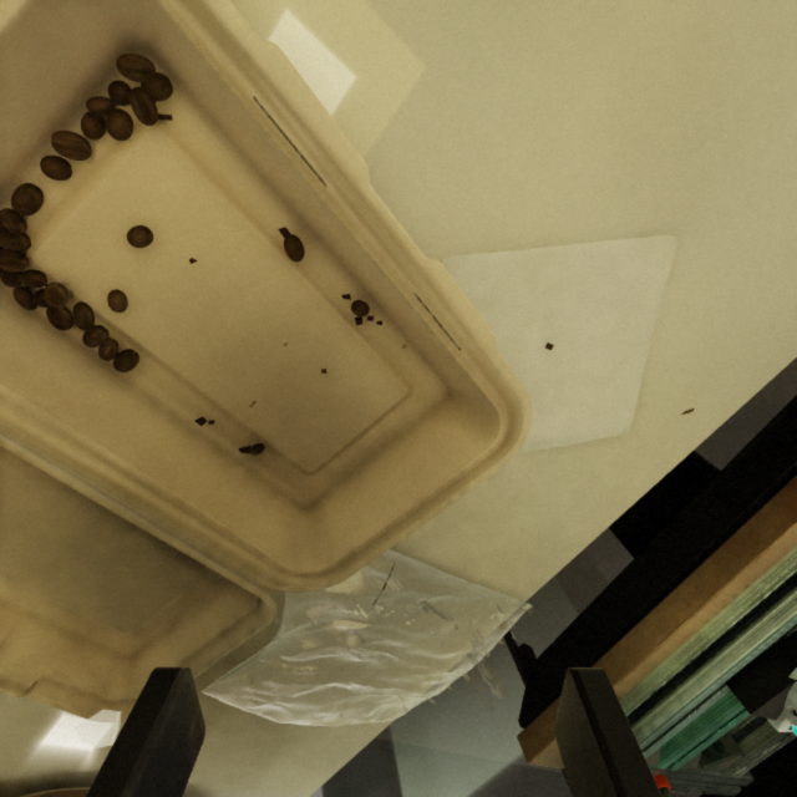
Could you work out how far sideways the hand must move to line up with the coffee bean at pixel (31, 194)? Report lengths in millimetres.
Something like 132 mm to the left.

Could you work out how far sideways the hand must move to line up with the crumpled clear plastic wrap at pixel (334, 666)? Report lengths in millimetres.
Something like 39 mm to the left.

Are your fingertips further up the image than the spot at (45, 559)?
No.

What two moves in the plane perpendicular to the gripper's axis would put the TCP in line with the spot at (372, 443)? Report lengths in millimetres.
The alignment correction needed for the spot at (372, 443) in the gripper frame is 10 mm to the left and 33 mm down.

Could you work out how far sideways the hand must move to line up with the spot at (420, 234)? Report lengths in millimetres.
Something like 14 mm to the right.

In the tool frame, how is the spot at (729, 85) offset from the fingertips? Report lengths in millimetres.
In the gripper frame, the offset from the fingertips to the spot at (729, 85) is 154 mm to the right, 139 mm up and 180 mm forward.

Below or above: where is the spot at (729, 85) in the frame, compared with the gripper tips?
The spot at (729, 85) appears above the gripper tips in the frame.

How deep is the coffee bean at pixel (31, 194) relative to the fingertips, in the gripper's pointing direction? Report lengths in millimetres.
The coffee bean at pixel (31, 194) is 117 mm ahead.

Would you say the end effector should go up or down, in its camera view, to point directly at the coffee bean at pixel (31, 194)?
Needs to go up.

